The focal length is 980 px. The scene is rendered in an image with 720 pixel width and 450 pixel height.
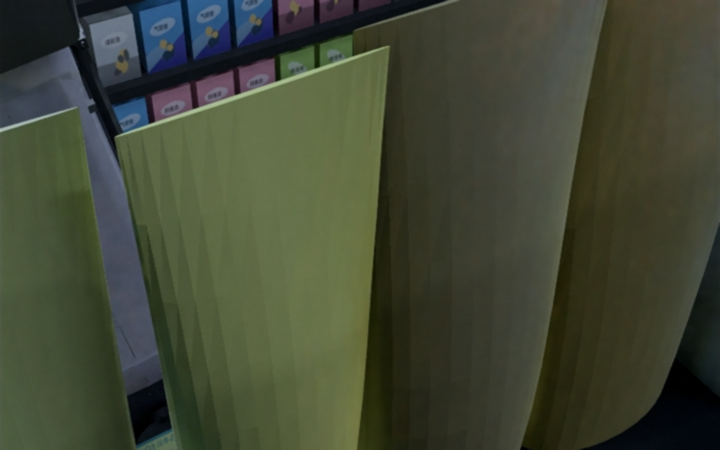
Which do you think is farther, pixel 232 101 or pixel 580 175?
pixel 580 175

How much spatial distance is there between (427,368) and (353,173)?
66mm

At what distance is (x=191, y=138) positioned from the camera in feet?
0.509

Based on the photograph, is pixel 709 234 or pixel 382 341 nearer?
pixel 382 341

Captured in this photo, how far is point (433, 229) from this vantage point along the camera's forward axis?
0.666 ft

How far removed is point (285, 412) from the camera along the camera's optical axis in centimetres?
20.0

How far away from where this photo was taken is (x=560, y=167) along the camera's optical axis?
0.216m

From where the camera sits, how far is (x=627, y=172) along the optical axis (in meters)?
0.238

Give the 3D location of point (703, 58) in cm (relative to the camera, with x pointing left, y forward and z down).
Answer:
(-8.1, 23.2, -3.9)

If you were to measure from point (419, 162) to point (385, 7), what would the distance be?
2.174 metres

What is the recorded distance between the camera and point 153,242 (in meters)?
0.164

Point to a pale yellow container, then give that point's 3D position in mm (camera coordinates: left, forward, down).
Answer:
[298, 188], at (11, 171, -6)

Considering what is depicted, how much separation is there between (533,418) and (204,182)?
6.56 inches

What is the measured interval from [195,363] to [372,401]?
6.2 centimetres

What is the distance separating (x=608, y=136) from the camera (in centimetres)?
23.0

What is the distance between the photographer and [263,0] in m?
2.128

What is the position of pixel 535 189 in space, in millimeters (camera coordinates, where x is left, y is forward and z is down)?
(-38, 213, -8)

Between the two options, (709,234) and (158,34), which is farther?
(158,34)
